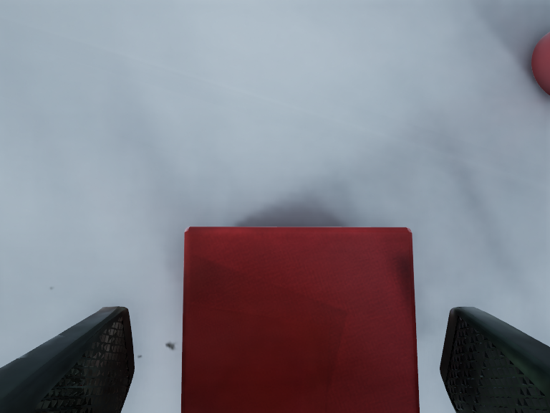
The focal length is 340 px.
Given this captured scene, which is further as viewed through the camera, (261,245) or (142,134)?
(142,134)

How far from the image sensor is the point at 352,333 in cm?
6.9

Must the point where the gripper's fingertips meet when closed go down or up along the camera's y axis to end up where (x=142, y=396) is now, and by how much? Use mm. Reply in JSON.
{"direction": "down", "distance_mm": 31}

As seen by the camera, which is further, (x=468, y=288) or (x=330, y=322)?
(x=468, y=288)

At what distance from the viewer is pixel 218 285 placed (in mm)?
70

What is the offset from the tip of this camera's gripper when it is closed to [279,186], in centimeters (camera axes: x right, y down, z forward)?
(-0.1, -4.1, 3.5)

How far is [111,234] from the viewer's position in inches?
4.74

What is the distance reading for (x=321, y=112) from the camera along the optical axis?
0.407 feet

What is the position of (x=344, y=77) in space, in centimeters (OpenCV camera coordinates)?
(2.6, -4.8, 12.5)

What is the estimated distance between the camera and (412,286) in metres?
0.070

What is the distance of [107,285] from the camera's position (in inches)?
4.67

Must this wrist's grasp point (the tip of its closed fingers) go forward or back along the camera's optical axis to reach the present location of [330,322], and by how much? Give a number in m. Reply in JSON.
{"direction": "back", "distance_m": 0.017}

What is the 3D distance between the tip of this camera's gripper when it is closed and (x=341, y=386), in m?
0.021

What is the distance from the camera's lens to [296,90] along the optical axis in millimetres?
125

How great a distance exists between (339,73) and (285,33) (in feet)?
0.084

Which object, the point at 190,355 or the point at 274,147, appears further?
the point at 274,147

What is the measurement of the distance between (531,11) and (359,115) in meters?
0.078

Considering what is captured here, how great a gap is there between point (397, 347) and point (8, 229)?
0.132 metres

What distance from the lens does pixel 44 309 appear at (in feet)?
0.387

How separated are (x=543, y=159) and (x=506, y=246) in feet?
0.114

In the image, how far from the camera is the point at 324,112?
0.124 meters

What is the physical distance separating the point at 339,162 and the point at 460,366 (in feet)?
0.235

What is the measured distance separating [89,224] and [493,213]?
14.5 cm

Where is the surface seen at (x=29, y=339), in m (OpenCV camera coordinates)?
(-0.085, 0.046, 0.117)

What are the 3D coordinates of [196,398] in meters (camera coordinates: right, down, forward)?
(-0.016, 0.039, 0.068)
